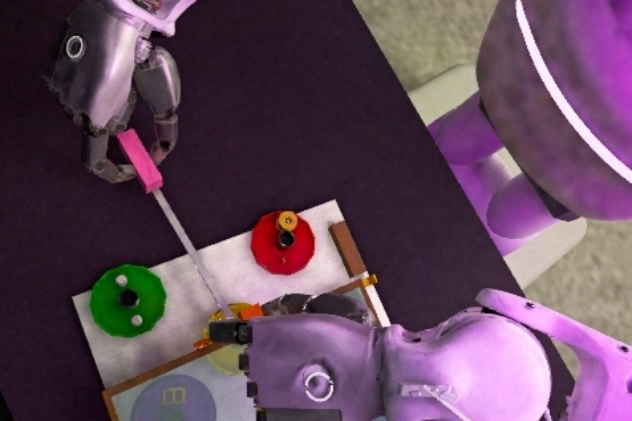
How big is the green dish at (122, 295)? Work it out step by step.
True size ≈ 7.4 cm
Edges: (115, 268), (140, 334)
Size in the image = sqrt((140 - 115)^2 + (334 - 268)^2) = 71 px
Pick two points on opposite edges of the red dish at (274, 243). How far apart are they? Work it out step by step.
True size ≈ 7.5 cm
Edges: (268, 214), (296, 272)
Size in the image = sqrt((296 - 268)^2 + (272 - 214)^2) = 64 px
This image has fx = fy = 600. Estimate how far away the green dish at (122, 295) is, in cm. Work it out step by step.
Distance from the camera = focal length * true size / size in the image = 600 * 7.4 / 71 = 62.5 cm
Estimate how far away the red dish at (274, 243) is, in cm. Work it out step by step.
Distance from the camera = focal length * true size / size in the image = 600 * 7.5 / 64 = 70.3 cm
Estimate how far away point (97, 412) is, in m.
0.596
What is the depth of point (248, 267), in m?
0.676
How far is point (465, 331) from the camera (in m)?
0.377
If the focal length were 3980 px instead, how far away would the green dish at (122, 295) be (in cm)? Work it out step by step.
Distance from the camera = focal length * true size / size in the image = 3980 * 7.4 / 71 = 414.8 cm
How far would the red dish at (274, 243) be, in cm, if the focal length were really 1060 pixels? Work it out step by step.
Distance from the camera = focal length * true size / size in the image = 1060 * 7.5 / 64 = 124.2 cm
